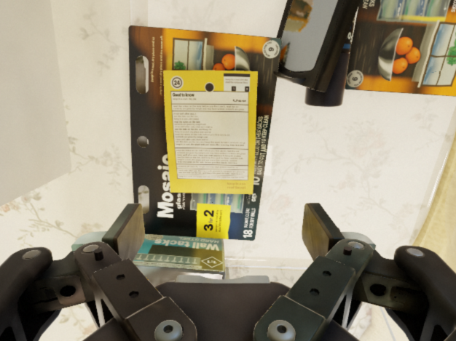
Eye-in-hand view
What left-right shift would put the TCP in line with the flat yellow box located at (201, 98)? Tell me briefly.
Approximately 0.8 inches to the left.

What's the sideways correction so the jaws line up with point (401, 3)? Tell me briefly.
5.7 inches to the right or so.

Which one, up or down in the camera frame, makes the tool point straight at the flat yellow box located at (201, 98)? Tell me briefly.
Up, in its own frame.

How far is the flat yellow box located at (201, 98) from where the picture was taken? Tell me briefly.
9.6 inches from the camera.

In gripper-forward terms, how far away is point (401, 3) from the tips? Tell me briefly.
Estimated 4.7 inches.

